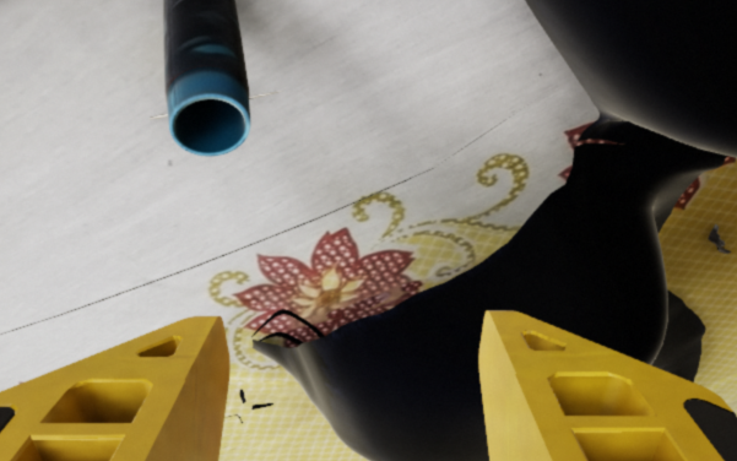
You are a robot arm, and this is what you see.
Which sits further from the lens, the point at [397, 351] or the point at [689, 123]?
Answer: point at [397, 351]
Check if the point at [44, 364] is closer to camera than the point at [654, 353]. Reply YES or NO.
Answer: NO
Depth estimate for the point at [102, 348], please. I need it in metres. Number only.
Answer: 0.279
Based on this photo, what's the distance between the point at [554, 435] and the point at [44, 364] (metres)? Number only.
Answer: 0.232
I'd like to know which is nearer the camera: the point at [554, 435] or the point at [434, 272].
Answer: point at [554, 435]
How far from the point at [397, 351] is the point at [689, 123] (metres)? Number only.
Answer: 0.105
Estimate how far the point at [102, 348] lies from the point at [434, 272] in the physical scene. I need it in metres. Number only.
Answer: 0.121
